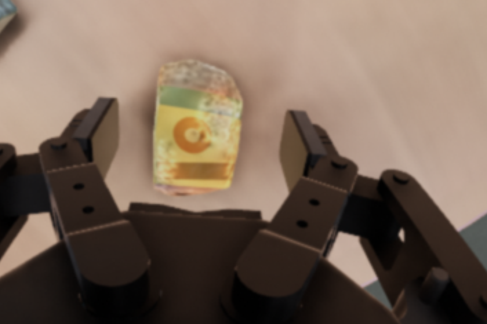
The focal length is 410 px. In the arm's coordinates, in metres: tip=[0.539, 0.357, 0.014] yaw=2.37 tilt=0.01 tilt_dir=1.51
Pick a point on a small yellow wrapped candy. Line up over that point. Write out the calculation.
Small yellow wrapped candy: at (211, 105)
Where the gripper would land: (201, 118)
Offset right in the image ≈ 0.004 m
Offset up in the image ≈ 0.005 m
Image right, in the arm's axes = (cos(yaw), sin(yaw)) = (cos(2.37), sin(2.37)) = (-0.717, 0.697)
Image up, in the arm's axes = (-sin(yaw), cos(yaw)) = (-0.697, -0.717)
Move = offset right × image right + offset up × image up = 0.004 × (-0.717, 0.697) + 0.005 × (-0.697, -0.717) = (-0.006, -0.001) m
Target = tip + move = (0.539, 0.357) + (-0.006, -0.001) = (0.533, 0.356) m
Distance to move = √((-0.006)² + (-0.001)²) = 0.006 m
Lined up before moving (within 0.02 m)? 0.006 < 0.02, so yes
